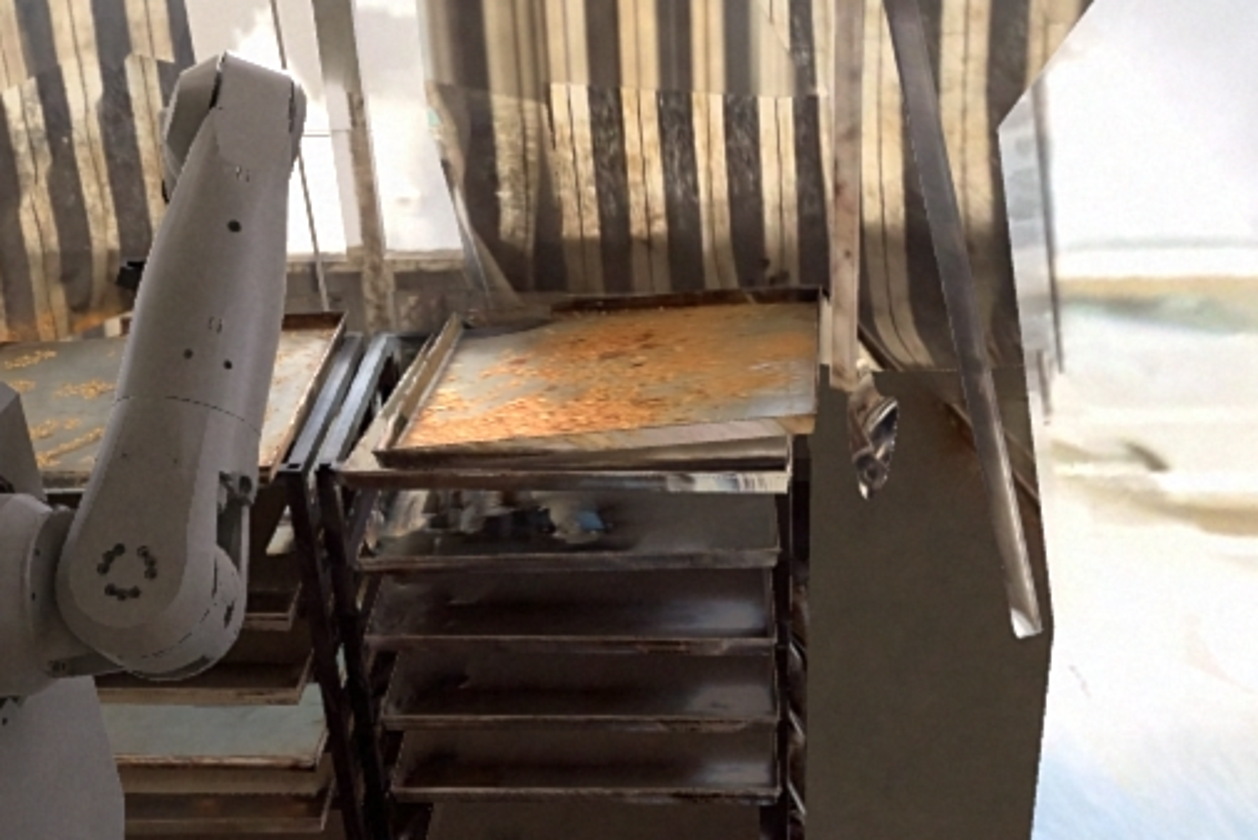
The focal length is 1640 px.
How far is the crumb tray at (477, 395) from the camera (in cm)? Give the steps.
Physical size ≈ 47.1 cm
Edge pixels: (406, 391), (819, 356)
Apparent size = √((819 - 406)² + (391 - 356)²) = 414 px
Depth = focal length × physical size / apparent size = 1640 × 47.1 / 414 = 186.6 cm
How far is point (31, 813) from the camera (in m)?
1.33
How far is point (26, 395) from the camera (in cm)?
192.3
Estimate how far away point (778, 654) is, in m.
2.02
